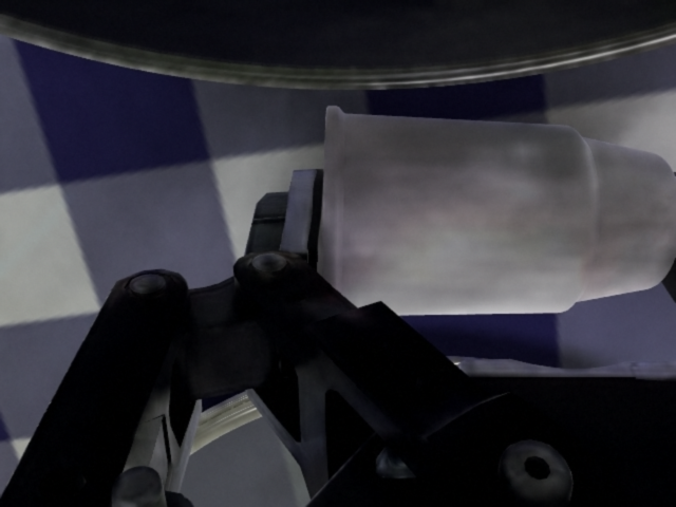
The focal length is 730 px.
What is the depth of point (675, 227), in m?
0.142
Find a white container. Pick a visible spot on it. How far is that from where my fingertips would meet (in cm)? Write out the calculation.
Where the fingertips would meet: pixel (480, 191), depth ≈ 16.9 cm
White container: pixel (415, 200), depth ≈ 13.5 cm
Ahead = object depth - fingertip depth = 13.5 - 16.9 = -3.4 cm
Right of the fingertips ≈ -1.8 cm
Down from the fingertips ≈ 0.5 cm
Total distance = √(ahead² + right² + down²) = √((-3.4)² + (-1.8)² + 0.5²) = 3.9 cm
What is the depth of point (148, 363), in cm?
9.7
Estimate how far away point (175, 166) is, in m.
0.197
